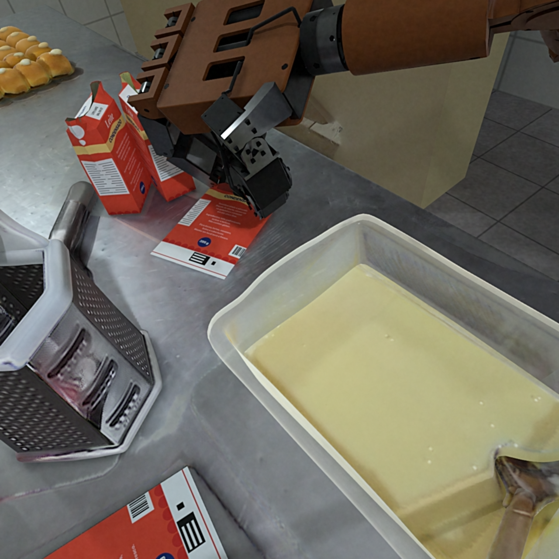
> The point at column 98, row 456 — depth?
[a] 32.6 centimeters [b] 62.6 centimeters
a
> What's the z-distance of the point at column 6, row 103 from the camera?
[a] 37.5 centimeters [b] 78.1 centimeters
b
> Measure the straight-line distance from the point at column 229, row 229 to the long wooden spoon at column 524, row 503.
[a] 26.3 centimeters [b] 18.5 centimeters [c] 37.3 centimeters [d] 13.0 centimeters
c
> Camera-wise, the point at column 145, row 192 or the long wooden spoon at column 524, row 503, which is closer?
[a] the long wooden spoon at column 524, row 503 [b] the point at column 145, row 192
a
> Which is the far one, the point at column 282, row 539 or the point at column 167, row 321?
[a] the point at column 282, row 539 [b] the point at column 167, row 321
b
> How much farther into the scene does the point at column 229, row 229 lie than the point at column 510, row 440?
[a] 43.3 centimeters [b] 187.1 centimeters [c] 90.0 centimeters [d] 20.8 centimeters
d
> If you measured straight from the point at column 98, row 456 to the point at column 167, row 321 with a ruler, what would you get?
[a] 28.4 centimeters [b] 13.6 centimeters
b
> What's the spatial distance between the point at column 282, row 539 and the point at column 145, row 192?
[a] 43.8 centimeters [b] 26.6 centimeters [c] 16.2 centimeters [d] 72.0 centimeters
a
